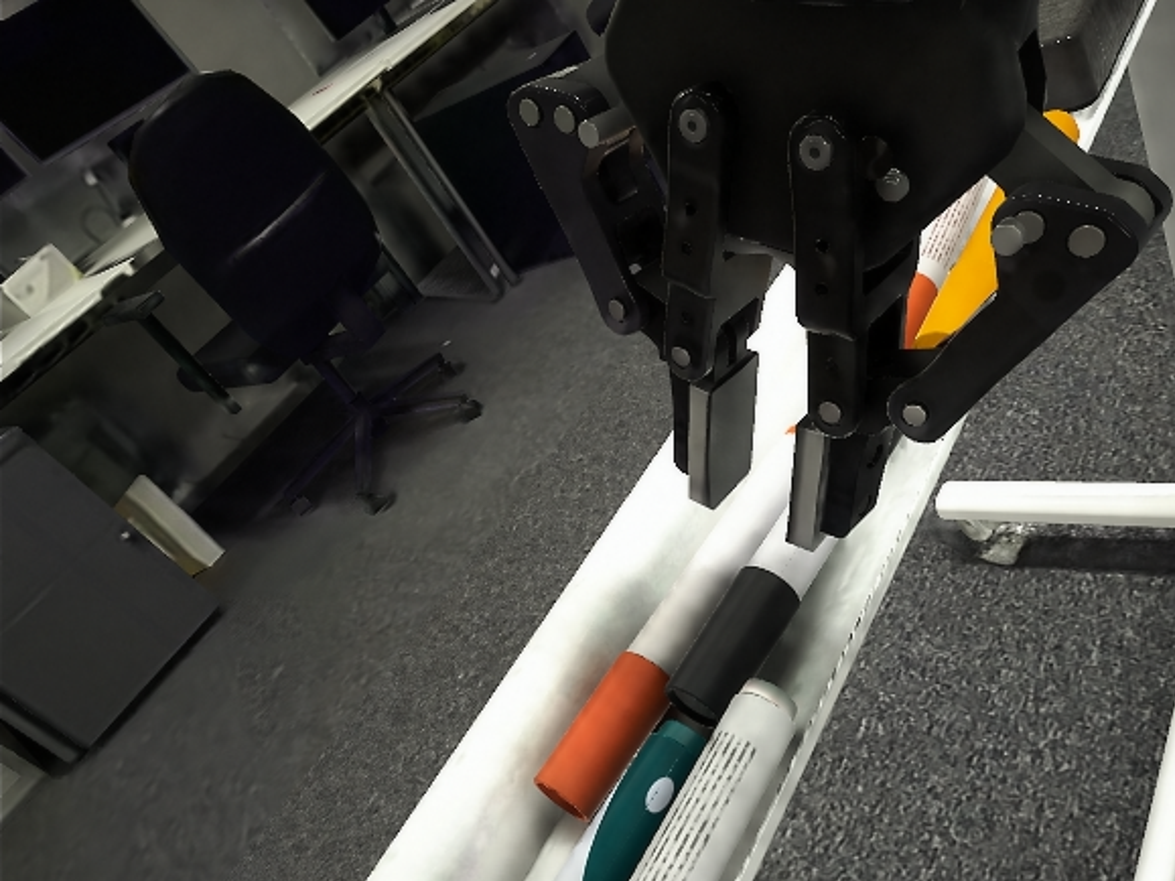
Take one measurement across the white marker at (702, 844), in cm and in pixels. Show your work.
Actual span ≈ 1.6 cm
Edges: (663, 822), (728, 859)
Span in pixels = √((728 − 663)² + (859 − 822)²) = 75 px
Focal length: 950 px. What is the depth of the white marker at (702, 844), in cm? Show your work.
Depth = focal length × actual span ÷ span in pixels = 950 × 1.6 ÷ 75 = 20.3 cm
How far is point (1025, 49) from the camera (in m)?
0.157
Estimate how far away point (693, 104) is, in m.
0.172
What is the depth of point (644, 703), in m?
0.251
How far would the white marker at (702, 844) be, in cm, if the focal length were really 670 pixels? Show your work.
Depth = focal length × actual span ÷ span in pixels = 670 × 1.6 ÷ 75 = 14.3 cm
